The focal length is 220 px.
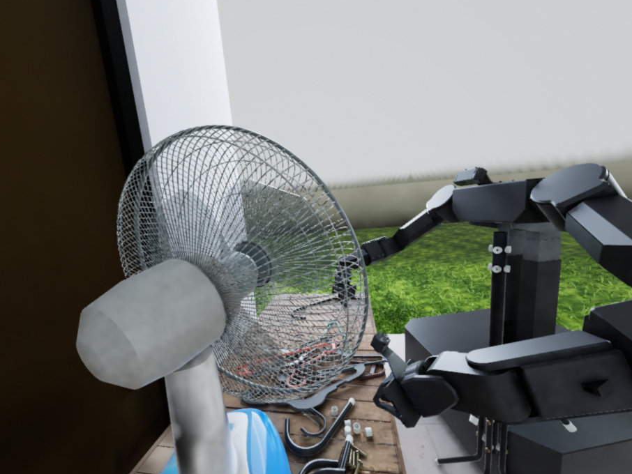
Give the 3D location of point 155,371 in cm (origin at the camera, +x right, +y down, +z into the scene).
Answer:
(-15.8, 13.4, 21.2)

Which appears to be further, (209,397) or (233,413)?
(233,413)

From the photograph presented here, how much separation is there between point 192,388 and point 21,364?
0.45m

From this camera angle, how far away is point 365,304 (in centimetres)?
27.4

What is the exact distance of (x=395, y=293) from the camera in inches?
88.66

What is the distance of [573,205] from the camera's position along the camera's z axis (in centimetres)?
47.5

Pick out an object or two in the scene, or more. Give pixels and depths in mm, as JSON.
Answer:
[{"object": "black pole", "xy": [501, 447], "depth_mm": 532}, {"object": "thick dark grey hanger", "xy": [302, 406], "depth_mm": 524}]

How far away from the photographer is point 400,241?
109.5 cm

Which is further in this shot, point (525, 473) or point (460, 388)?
point (525, 473)

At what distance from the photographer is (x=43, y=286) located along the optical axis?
46.3 cm

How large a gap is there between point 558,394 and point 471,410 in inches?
3.86

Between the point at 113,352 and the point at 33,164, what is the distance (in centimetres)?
56.4

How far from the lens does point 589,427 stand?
52.6 centimetres

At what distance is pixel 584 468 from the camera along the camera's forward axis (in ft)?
1.60

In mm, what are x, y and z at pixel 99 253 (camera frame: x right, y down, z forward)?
(-580, 47, 581)

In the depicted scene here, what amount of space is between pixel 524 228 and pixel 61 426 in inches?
49.78

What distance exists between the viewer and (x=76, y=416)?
49.7cm

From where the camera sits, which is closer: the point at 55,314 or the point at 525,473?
the point at 55,314
